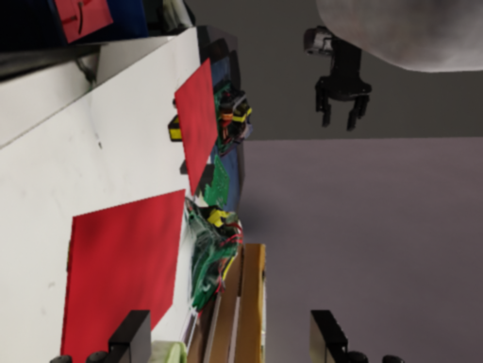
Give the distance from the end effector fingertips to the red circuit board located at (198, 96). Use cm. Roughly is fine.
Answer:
34
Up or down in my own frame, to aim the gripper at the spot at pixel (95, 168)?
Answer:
up
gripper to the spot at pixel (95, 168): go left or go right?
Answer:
left
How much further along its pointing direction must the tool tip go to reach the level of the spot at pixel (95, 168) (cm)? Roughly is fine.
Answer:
13
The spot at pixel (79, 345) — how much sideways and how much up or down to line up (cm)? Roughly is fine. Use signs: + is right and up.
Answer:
[-8, -4]
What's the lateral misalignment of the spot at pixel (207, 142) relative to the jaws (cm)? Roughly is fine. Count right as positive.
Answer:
-5
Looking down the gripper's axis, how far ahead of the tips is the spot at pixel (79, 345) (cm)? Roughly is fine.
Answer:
5
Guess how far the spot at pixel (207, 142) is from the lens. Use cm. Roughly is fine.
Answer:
46
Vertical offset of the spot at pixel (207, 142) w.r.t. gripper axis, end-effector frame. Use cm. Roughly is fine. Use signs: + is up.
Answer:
+8
